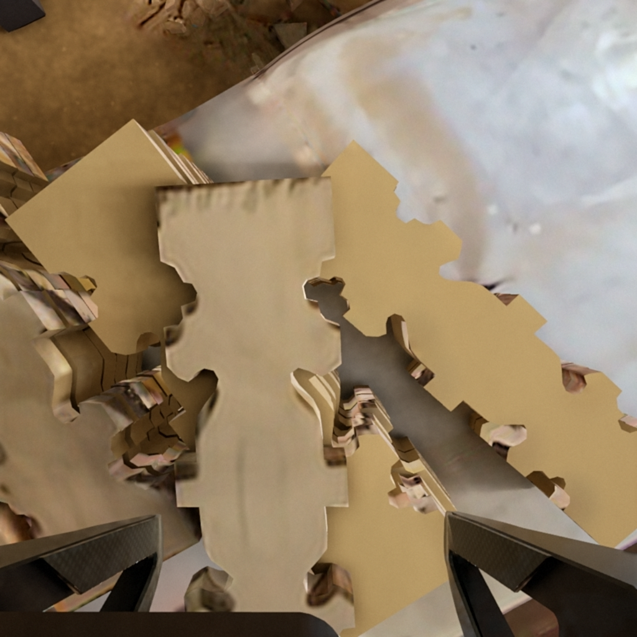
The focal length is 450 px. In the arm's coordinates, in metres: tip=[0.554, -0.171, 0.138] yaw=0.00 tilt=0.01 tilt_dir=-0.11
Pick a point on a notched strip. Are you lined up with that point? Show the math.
Notched strip: at (216, 236)
Going straight down, the gripper lands at: (307, 482)
Error right in the picture ~ -0.033 m
Error up in the picture ~ 0.091 m
Picture right, in the arm's axes = (cos(yaw), sin(yaw)) = (cos(0.00), sin(0.00)) = (1.000, 0.000)
Picture up, in the arm's axes = (-sin(yaw), cos(yaw)) = (0.000, 1.000)
Move = error right * picture right + error up * picture up = -0.033 * (1.000, 0.000) + 0.091 * (0.000, 1.000) = (-0.033, 0.091) m
Target = tip + move = (0.554, -0.171) + (-0.033, 0.091) = (0.521, -0.080) m
Length of the move = sqrt((-0.033)**2 + 0.091**2) = 0.097 m
Lined up (within 0.02 m)? 0.097 >= 0.02, so no
